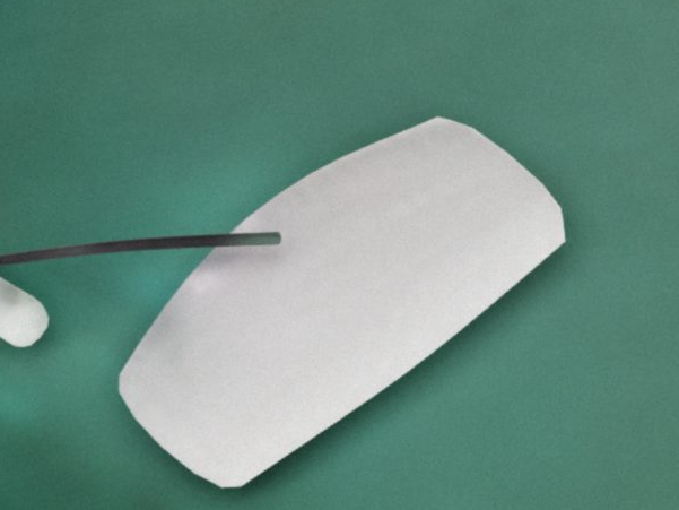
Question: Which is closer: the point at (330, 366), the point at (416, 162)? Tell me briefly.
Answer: That would be the point at (330, 366).

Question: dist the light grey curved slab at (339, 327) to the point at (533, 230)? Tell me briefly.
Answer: ~76mm

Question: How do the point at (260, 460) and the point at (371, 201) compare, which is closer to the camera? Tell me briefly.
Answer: The point at (260, 460) is the nearer one.

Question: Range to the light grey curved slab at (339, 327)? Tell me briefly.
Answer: Estimated at 212mm.

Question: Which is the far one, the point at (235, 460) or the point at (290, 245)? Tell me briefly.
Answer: Looks like the point at (290, 245).

